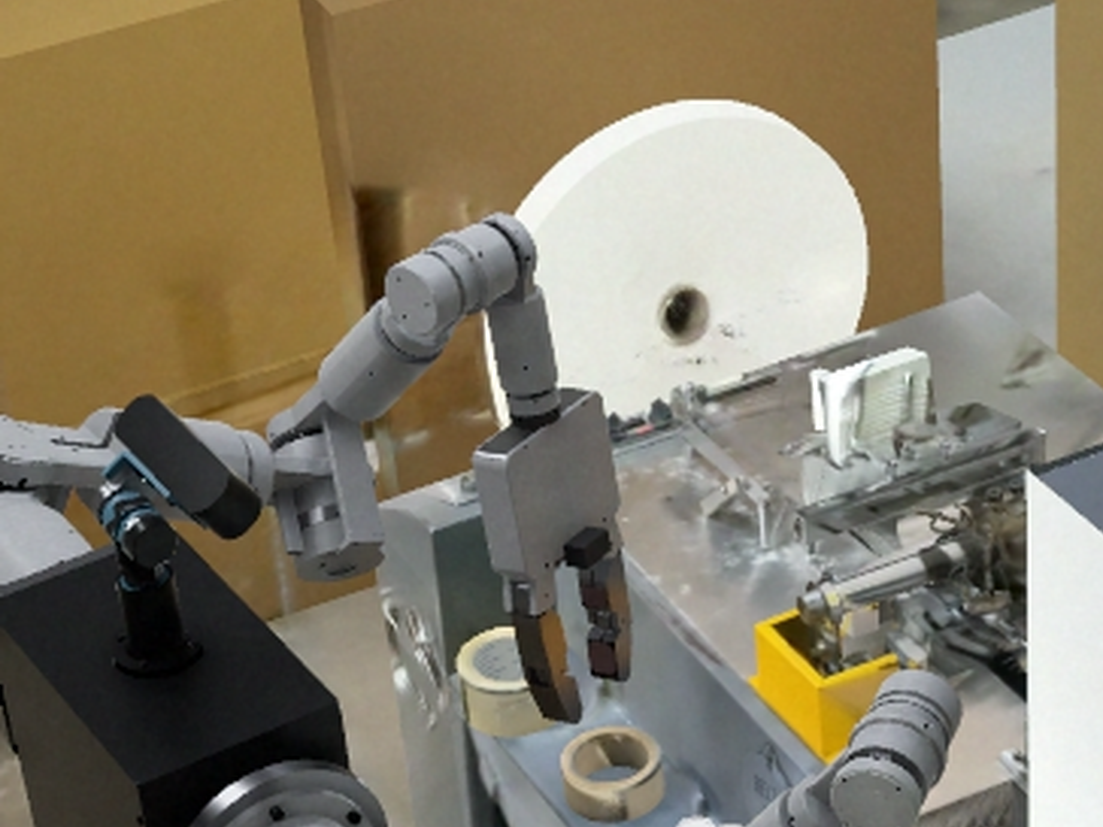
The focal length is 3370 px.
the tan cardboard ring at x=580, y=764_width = 0.10 metres
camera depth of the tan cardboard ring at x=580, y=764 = 3.37 metres
